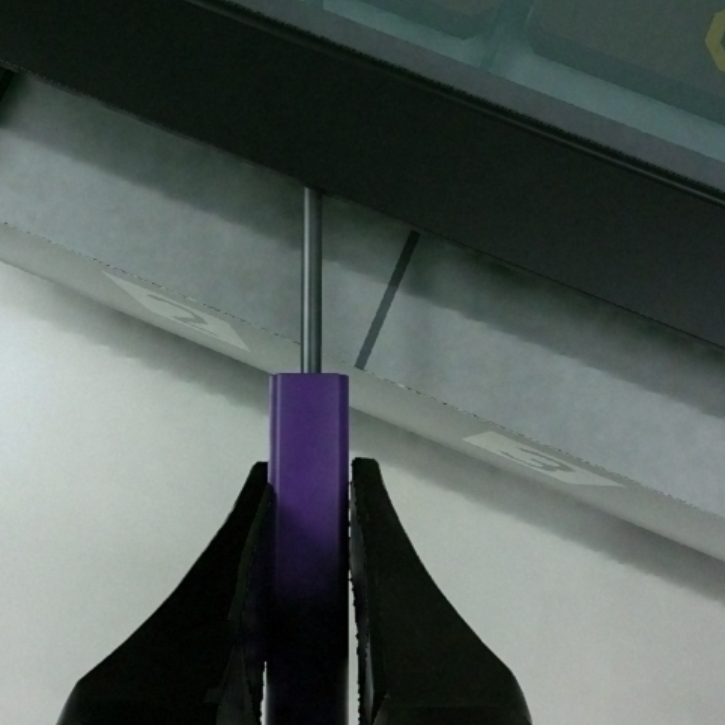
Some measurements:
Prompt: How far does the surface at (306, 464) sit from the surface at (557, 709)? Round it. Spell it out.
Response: Twenty-one centimetres

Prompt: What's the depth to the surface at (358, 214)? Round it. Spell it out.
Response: Eighteen centimetres

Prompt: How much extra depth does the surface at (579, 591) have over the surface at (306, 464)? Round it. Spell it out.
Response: Fourteen centimetres

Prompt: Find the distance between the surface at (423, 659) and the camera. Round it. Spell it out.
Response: Eight centimetres

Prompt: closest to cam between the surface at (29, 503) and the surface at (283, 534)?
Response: The surface at (283, 534)

